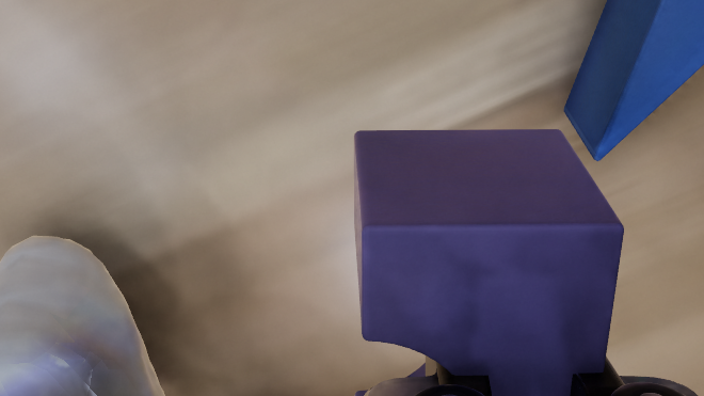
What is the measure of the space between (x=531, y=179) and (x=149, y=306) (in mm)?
202

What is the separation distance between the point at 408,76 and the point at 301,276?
79 mm

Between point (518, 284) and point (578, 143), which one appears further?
point (578, 143)

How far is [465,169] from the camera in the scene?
0.141 meters

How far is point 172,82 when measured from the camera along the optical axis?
0.895 ft

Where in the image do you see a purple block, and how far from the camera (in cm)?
(435, 257), 12.6 cm

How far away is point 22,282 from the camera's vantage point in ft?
0.839

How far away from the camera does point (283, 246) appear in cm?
30.0

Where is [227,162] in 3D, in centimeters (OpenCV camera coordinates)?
(-4.0, -1.1, 28.6)

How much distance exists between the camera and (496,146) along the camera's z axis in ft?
0.491

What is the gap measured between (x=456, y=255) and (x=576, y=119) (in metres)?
0.154

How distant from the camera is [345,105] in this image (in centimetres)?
27.8

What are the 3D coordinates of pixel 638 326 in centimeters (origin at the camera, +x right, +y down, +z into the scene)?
(10.2, 4.6, 32.0)

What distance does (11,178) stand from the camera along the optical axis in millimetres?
286

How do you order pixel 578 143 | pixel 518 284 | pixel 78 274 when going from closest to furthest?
pixel 518 284, pixel 78 274, pixel 578 143

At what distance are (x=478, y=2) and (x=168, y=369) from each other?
16.8 cm

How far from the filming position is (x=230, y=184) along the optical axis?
0.289 m

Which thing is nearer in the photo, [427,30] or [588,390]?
[588,390]
